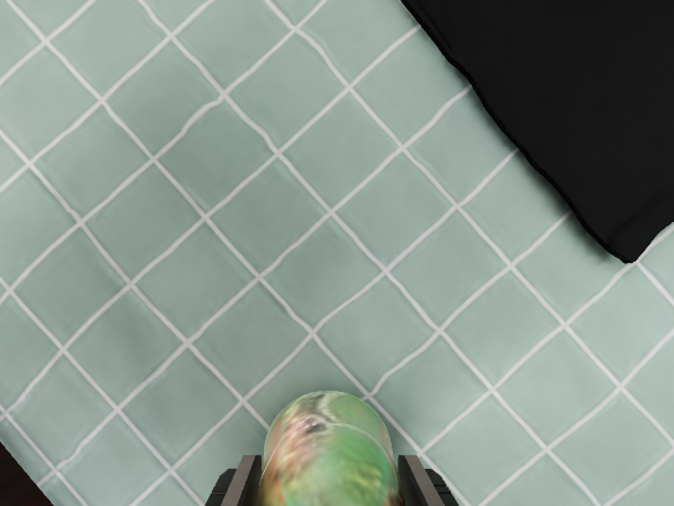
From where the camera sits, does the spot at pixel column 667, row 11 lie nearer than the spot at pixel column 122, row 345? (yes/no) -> no
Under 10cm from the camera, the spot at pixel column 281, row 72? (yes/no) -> no
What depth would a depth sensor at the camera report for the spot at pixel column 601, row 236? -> 16.1cm
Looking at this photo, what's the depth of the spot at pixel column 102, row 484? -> 15.3cm
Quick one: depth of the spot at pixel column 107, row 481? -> 15.3cm
